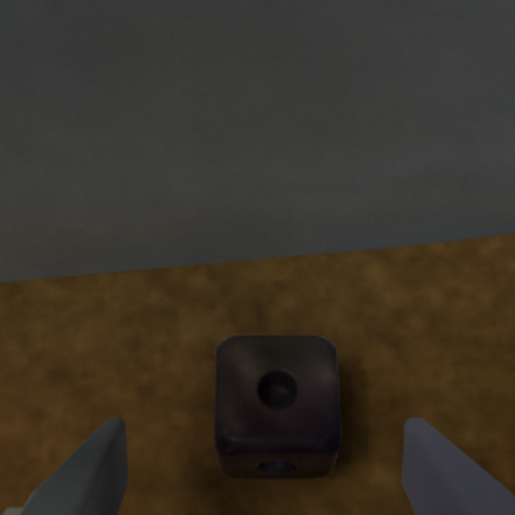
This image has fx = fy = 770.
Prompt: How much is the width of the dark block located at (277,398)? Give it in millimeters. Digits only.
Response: 35

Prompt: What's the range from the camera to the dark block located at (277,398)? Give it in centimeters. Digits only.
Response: 22.8

